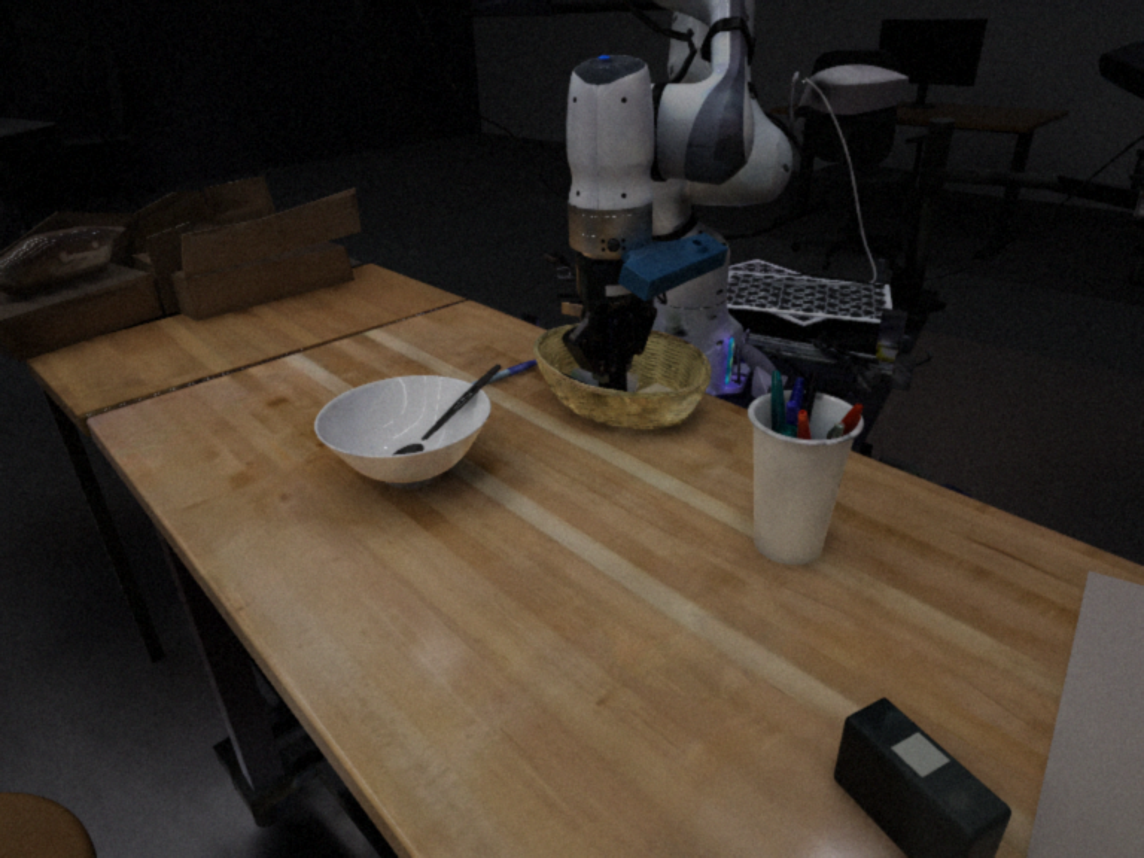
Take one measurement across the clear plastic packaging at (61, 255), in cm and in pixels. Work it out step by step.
Physical span ≈ 7.8 cm
Edge pixels: (57, 231), (67, 282)
Apparent span = √((67 − 57)² + (282 − 231)²) = 52 px
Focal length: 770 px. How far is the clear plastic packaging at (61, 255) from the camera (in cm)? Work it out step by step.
Distance from the camera = focal length × physical span ÷ apparent span = 770 × 7.8 ÷ 52 = 115.5 cm
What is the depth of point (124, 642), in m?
1.922
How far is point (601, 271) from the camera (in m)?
0.805
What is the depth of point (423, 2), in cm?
126.5
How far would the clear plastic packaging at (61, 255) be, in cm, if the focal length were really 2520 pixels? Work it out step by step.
Distance from the camera = focal length × physical span ÷ apparent span = 2520 × 7.8 ÷ 52 = 378.0 cm
